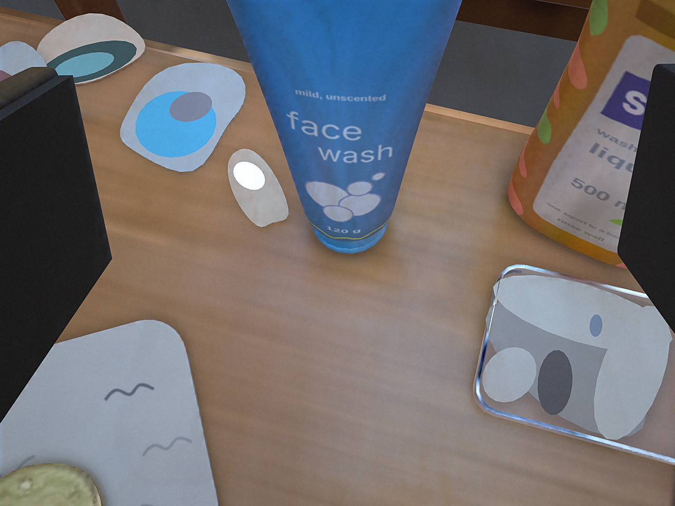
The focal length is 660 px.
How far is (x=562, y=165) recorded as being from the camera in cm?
25.9

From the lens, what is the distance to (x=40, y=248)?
7.9 cm

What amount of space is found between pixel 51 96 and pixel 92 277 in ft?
0.085

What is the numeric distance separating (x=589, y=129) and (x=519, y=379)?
0.113 m

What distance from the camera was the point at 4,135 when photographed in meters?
0.071

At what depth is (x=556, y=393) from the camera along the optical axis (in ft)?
0.932

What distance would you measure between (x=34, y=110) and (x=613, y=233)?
25.3 cm

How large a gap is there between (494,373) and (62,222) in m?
0.236

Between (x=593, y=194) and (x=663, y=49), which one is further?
(x=593, y=194)

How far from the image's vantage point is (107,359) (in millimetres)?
306

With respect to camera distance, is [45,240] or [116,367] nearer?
[45,240]

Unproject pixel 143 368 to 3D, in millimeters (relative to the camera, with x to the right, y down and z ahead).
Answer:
(-89, 53, 303)

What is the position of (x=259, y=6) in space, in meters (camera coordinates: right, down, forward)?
(-0.023, -0.072, 0.193)

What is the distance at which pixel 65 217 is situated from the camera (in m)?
0.086

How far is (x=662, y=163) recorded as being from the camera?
0.083 m

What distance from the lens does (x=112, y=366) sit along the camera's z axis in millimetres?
304

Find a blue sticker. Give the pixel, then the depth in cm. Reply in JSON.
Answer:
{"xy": [200, 116], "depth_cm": 34.7}

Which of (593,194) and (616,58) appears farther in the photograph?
(593,194)
